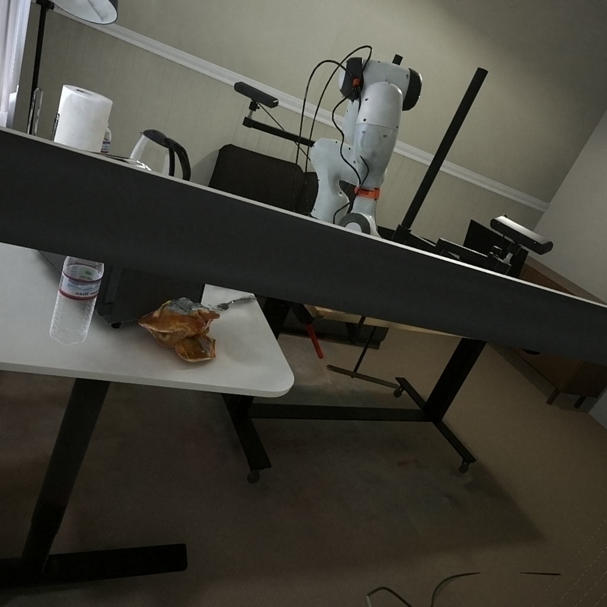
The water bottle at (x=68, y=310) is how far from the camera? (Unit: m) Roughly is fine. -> 0.8 m
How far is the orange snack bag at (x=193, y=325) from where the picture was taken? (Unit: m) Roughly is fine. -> 0.9 m
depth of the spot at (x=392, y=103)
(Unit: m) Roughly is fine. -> 1.2 m
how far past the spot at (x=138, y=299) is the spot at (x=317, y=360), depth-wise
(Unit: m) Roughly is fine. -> 1.8 m
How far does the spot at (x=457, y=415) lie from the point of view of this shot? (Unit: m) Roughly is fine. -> 2.9 m
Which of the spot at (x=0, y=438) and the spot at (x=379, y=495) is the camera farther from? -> the spot at (x=379, y=495)
